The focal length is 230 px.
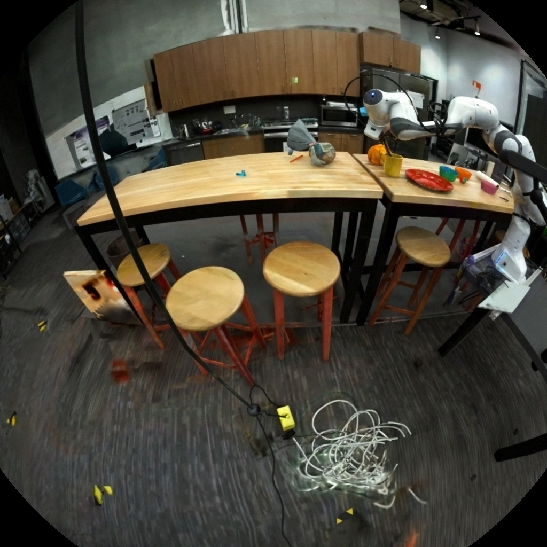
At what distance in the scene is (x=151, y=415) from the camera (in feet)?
3.471

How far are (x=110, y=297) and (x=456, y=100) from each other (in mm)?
2092

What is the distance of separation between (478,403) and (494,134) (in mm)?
1496

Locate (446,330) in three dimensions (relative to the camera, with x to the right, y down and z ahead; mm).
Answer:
(1276, 419, 1336)

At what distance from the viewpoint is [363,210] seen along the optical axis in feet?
2.968

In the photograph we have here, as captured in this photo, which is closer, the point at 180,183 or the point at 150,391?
the point at 180,183

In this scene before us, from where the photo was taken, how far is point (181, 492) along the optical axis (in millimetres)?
740

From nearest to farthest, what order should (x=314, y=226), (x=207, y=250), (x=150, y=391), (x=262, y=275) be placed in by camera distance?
(x=150, y=391) → (x=262, y=275) → (x=207, y=250) → (x=314, y=226)

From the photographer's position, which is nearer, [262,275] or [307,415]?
[307,415]

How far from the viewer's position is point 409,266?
4.980 ft

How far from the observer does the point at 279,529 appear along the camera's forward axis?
0.608 meters

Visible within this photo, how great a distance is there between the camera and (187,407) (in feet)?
3.654

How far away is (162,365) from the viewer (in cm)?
131.7

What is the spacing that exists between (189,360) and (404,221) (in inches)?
103.21

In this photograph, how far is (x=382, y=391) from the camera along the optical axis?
1.114m

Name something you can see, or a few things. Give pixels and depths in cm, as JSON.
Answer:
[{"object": "red plate", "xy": [421, 175], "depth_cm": 95.0}, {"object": "bread bag", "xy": [303, 137], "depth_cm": 101.7}, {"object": "yellow cup", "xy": [391, 166], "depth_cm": 89.5}, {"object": "wooden stool", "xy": [432, 246], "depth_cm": 102.9}]

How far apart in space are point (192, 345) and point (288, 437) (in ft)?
2.187

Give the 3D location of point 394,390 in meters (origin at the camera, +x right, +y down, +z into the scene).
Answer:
(0.706, 0.684, 1.103)
